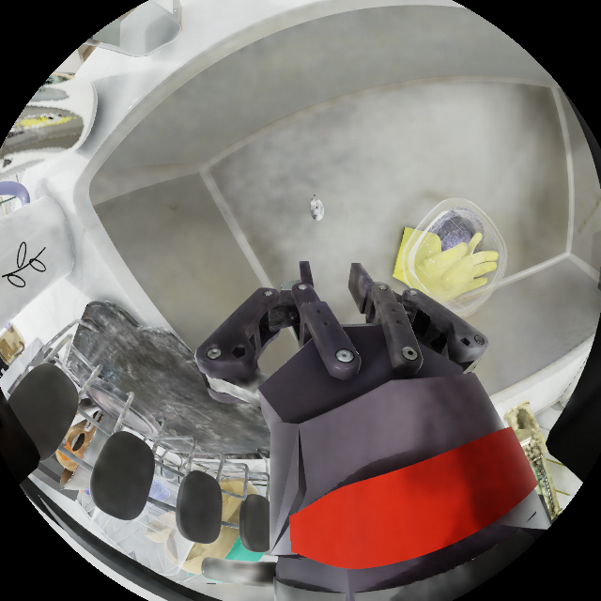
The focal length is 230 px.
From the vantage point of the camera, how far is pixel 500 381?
23.1cm

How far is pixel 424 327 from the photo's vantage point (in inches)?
4.90

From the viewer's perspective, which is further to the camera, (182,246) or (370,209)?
(370,209)

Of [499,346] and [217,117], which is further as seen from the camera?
[499,346]

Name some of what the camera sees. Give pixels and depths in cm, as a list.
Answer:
- drying rack (129, 473): 8.1 cm

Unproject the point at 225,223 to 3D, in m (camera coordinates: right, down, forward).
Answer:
(-0.115, -0.119, 0.330)

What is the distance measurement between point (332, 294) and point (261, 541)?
371 mm

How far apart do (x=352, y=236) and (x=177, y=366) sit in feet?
0.988

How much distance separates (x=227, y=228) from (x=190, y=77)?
25.9 cm

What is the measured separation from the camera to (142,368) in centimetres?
19.6

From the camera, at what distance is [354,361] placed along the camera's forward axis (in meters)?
0.074

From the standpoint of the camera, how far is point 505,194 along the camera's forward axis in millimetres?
267

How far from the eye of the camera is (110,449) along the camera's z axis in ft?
0.266

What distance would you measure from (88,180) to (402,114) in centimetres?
37.1

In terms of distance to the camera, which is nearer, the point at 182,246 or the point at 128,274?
the point at 128,274

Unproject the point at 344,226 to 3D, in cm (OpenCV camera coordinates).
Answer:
(6.7, -11.4, 34.1)

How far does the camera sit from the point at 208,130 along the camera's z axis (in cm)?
18.3

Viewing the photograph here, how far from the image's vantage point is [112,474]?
0.233ft
